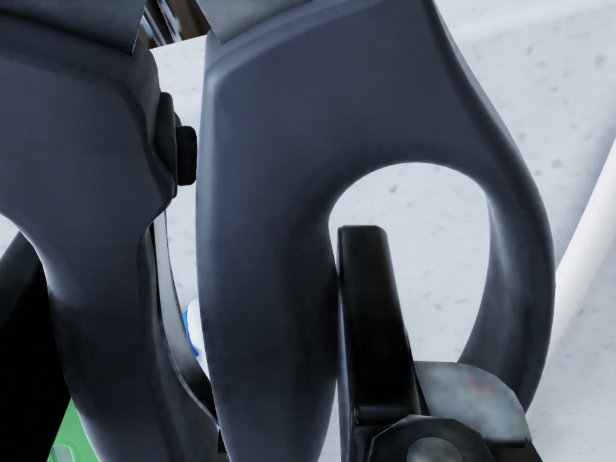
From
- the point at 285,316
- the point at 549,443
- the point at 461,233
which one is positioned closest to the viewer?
the point at 285,316

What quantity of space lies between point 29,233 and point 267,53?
0.034 meters

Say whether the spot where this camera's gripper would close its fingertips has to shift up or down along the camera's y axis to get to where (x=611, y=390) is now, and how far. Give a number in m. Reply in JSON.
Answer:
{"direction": "down", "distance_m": 0.062}

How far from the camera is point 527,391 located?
9.6 centimetres

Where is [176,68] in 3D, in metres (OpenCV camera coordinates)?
(-0.036, -0.044, 0.184)

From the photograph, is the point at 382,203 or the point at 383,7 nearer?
the point at 383,7

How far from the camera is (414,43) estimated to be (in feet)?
0.216

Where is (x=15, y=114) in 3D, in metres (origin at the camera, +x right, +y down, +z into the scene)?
(-0.030, -0.012, 0.069)

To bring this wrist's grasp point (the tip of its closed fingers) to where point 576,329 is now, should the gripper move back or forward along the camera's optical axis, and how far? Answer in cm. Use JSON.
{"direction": "forward", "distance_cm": 15.4}

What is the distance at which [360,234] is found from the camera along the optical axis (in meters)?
0.095

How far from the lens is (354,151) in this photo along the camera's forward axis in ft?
0.237

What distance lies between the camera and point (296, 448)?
10.4 cm

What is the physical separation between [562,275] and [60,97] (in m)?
0.185

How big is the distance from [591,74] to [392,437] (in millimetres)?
157

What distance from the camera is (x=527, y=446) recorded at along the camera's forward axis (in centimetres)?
6.8

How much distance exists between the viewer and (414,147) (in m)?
0.072

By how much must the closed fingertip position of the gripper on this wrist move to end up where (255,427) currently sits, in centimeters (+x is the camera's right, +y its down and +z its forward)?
(0.8, 2.2, -0.7)

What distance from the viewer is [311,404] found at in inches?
3.88

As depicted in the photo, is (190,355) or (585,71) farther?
(585,71)

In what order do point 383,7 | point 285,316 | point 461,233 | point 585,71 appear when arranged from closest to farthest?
point 383,7
point 285,316
point 585,71
point 461,233

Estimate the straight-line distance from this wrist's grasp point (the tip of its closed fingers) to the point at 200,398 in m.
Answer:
0.020

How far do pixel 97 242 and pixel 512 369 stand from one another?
59 millimetres

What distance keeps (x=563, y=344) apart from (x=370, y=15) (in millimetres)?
231

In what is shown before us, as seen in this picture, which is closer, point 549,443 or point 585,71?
point 585,71

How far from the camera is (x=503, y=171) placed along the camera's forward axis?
7.4 cm

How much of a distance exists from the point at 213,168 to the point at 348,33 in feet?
0.066

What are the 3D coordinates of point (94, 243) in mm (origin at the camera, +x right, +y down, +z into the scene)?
(-24, 1, 76)
